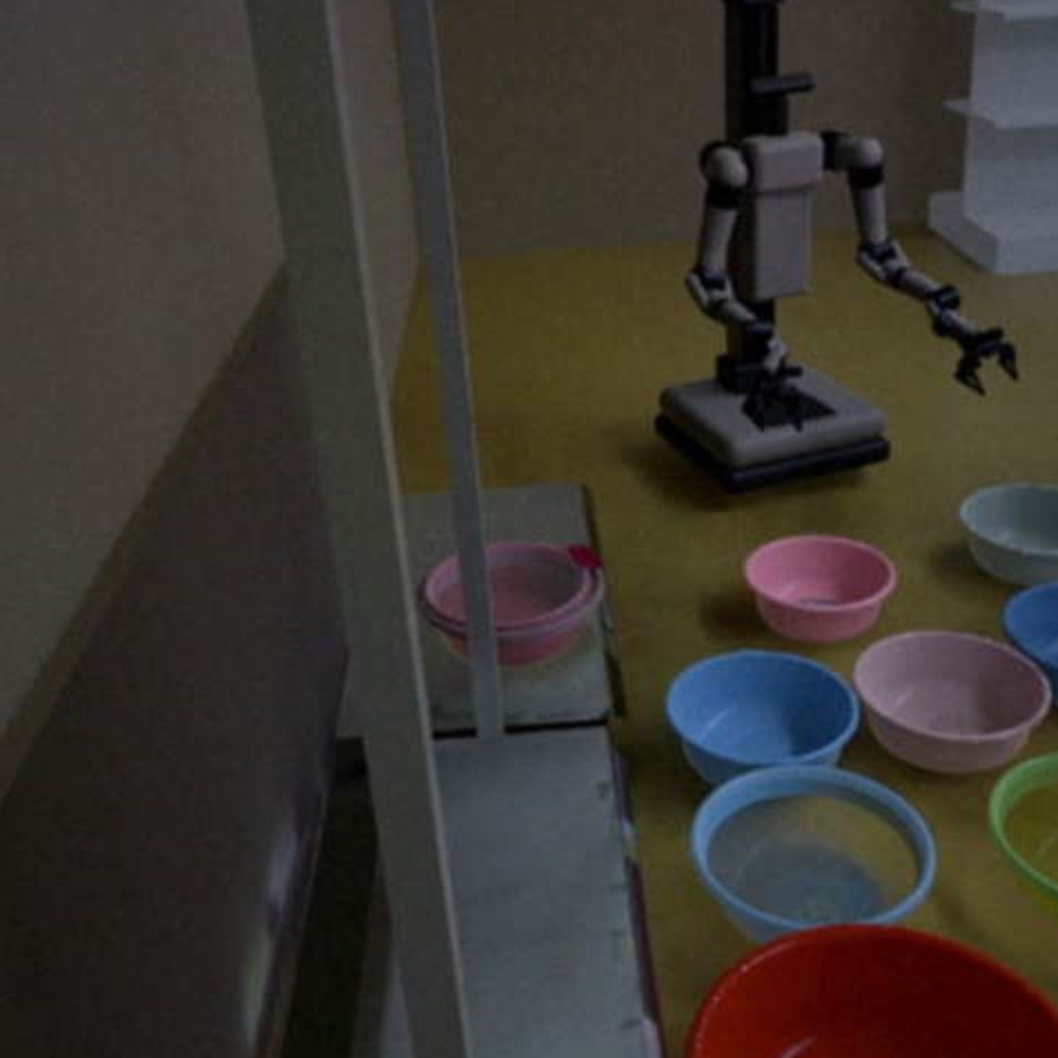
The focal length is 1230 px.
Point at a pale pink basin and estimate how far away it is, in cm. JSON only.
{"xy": [945, 696], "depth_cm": 243.5}
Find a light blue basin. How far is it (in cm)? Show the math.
Pixel: (718, 716)
Edges: (670, 728), (855, 698)
Size in pixels = sqrt((855 - 670)^2 + (728 - 698)^2) = 187 px
Real size ≈ 34.7 cm
Depth = focal length * real size / size in pixels = 1230 * 34.7 / 187 = 228.2 cm
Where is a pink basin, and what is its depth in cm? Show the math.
Pixel: (820, 586)
Edges: (750, 589), (892, 589)
Size in pixels = 892 - 750 = 142 px
Real size ≈ 29.5 cm
Depth = focal length * real size / size in pixels = 1230 * 29.5 / 142 = 255.5 cm
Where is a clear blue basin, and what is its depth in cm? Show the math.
Pixel: (767, 820)
Edges: (695, 865), (928, 833)
Size in pixels = sqrt((928 - 695)^2 + (865 - 833)^2) = 235 px
Real size ≈ 37.2 cm
Depth = focal length * real size / size in pixels = 1230 * 37.2 / 235 = 194.7 cm
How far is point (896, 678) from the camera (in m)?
2.440
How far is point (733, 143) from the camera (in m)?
3.181
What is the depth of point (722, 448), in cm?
317.4
